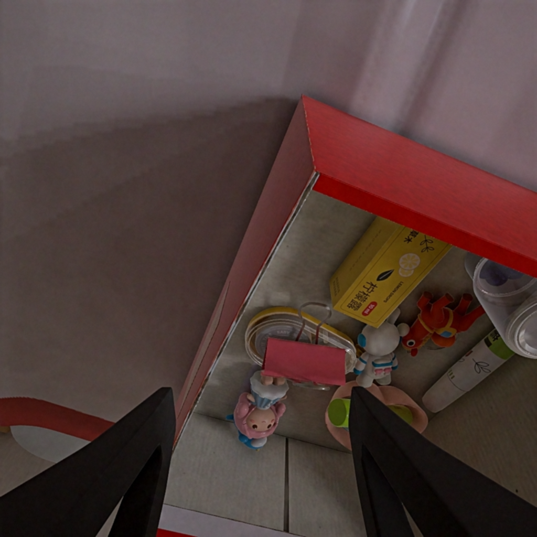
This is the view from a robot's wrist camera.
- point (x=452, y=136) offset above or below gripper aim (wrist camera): 6.0 cm up
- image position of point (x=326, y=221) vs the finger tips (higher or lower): higher
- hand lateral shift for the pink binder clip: 3.1 cm right
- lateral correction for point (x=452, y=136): right
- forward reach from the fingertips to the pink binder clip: 11.3 cm
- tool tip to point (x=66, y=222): 21.5 cm
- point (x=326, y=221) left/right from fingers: 3.5 cm right
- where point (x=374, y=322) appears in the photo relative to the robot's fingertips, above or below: above
